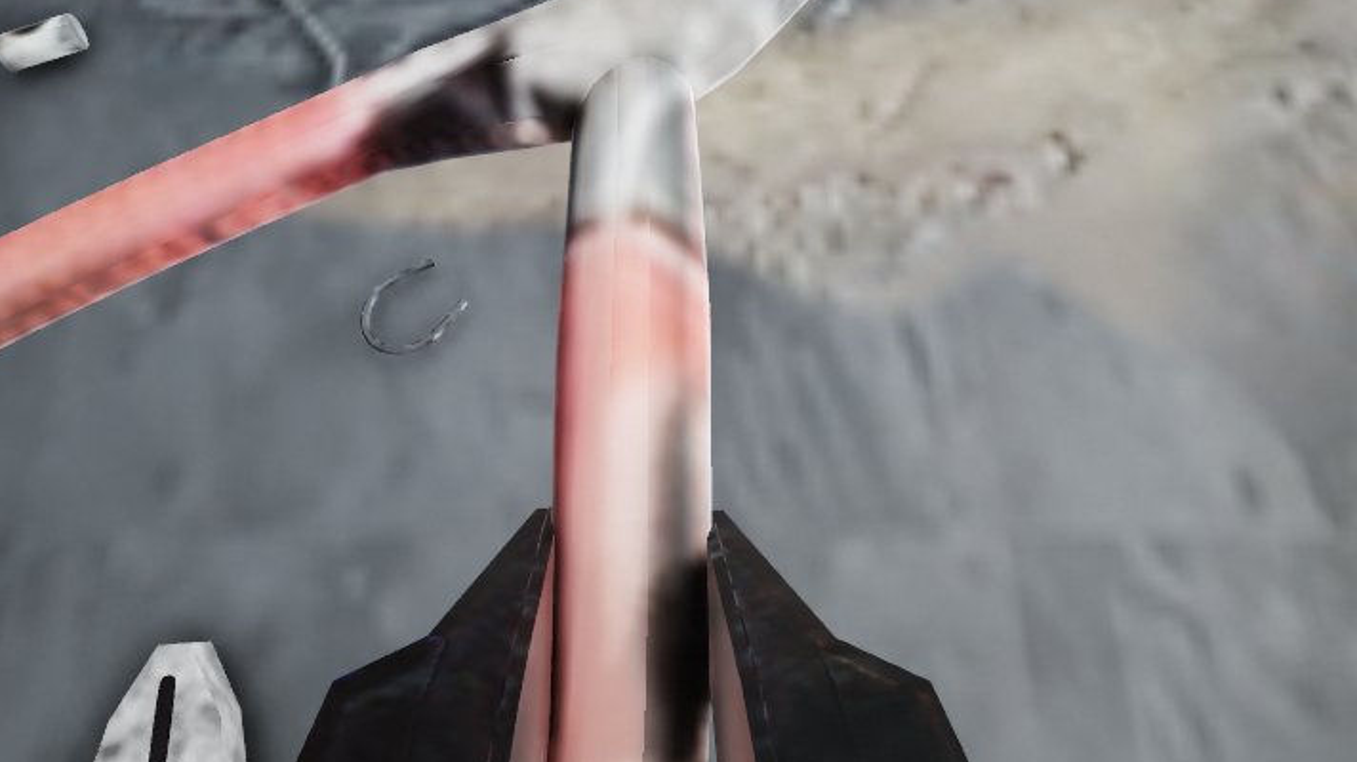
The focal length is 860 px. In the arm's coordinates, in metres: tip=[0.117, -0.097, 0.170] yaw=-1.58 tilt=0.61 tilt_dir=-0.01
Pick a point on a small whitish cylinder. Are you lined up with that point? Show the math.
Small whitish cylinder: at (25, 50)
Where the gripper would land if lowered vertically: (629, 553)
Error right in the image ≈ -0.145 m
Error up in the image ≈ 0.116 m
Image right, in the arm's axes = (cos(yaw), sin(yaw)) = (cos(-1.58), sin(-1.58)) = (-0.009, -1.000)
Image up, in the arm's axes = (-sin(yaw), cos(yaw)) = (1.000, -0.009)
Move = error right × image right + error up × image up = -0.145 × (-0.009, -1.000) + 0.116 × (1.000, -0.009) = (0.117, 0.144) m
Target = tip + move = (0.117, -0.097) + (0.117, 0.144) = (0.234, 0.047) m
Distance to move = √(0.117² + 0.144²) = 0.186 m
Lined up (within 0.02 m)? 0.186 ≥ 0.02, so no
